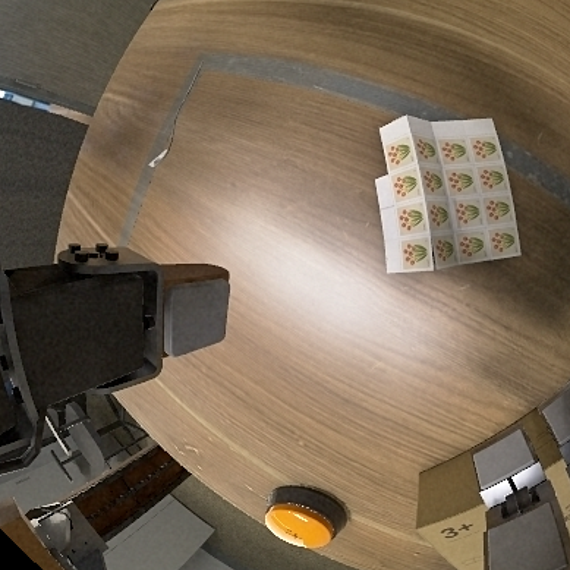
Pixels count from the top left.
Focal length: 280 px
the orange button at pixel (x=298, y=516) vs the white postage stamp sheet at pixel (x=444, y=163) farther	The orange button.
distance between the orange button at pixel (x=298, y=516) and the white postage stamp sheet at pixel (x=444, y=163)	32.1 cm.
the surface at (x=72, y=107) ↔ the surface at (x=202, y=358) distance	158.0 cm.
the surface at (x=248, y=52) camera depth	21.0 cm.
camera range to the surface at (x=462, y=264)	16.7 cm.
